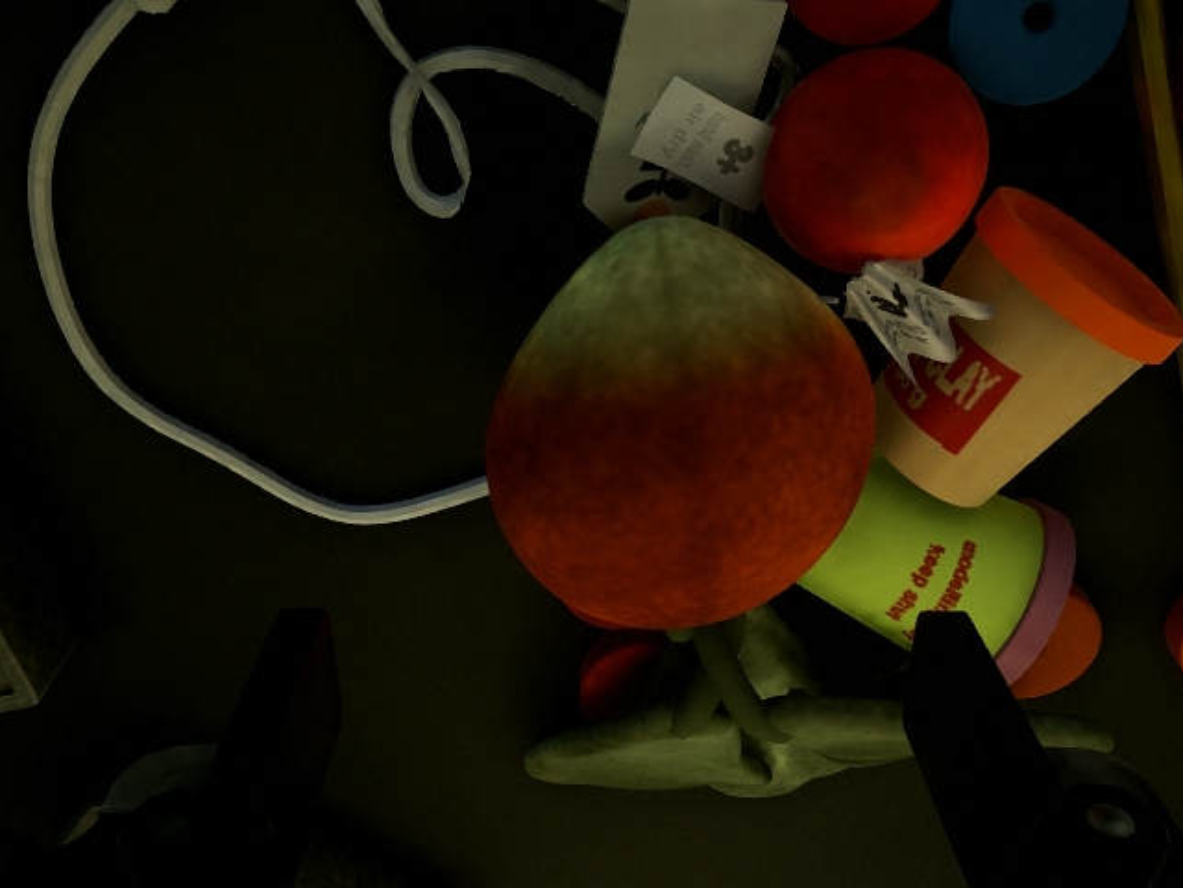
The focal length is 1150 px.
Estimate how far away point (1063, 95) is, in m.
0.233
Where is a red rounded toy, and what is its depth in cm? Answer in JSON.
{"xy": [873, 187], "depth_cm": 20.6}
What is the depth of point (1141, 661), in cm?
31.5
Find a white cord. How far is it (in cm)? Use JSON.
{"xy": [231, 457], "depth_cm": 28.0}
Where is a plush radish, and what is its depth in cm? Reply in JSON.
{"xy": [679, 359], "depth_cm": 20.0}
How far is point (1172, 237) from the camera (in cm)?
25.1
